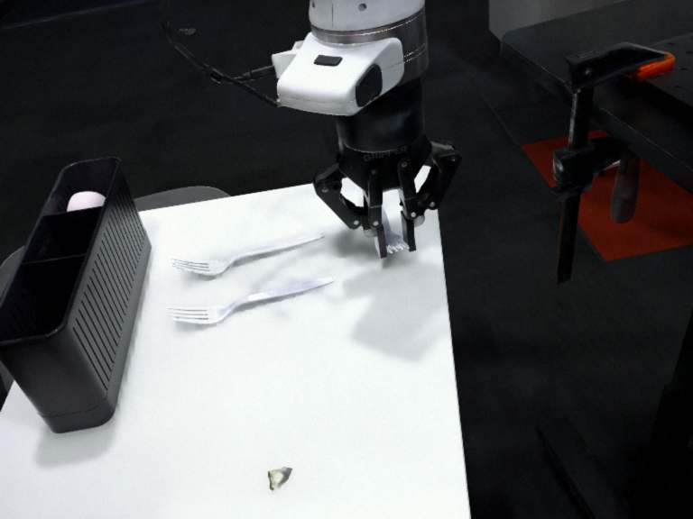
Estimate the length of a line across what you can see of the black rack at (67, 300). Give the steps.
Actual size: about 11.3 cm
Edges: (12, 270), (129, 299)
Apparent size = sqrt((129 - 12)^2 + (299 - 270)^2) = 121 px
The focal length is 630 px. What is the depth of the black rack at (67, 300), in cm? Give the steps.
Distance from the camera = focal length * actual size / apparent size = 630 * 11.3 / 121 = 58.8 cm
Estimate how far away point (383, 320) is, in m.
0.573
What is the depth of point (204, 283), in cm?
65.2
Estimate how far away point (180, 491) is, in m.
0.467
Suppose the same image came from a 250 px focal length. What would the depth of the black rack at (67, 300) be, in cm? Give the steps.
Distance from the camera = focal length * actual size / apparent size = 250 * 11.3 / 121 = 23.3 cm
